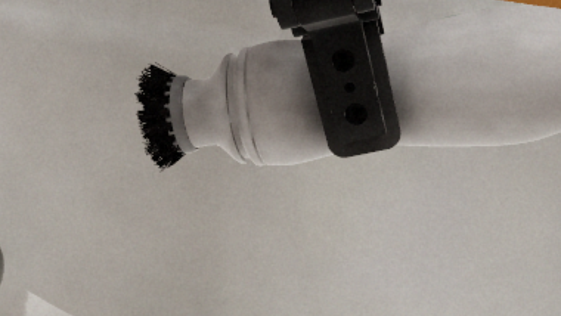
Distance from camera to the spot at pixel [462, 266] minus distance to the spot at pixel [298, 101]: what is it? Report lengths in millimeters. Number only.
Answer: 205
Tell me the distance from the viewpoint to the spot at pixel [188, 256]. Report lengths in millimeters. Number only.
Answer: 481
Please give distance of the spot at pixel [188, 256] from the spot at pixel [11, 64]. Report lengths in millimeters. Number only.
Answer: 174
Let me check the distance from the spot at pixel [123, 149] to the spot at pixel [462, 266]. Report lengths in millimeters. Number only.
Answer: 228
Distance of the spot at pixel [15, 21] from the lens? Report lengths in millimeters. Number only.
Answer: 503
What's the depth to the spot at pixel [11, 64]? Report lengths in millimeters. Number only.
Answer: 507
